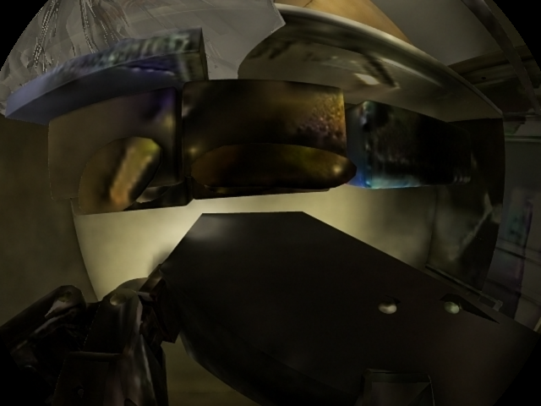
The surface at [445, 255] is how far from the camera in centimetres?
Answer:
30.6 centimetres
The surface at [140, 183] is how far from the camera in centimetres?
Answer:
11.6 centimetres
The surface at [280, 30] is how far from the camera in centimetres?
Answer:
10.0 centimetres
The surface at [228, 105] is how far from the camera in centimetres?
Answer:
12.7 centimetres
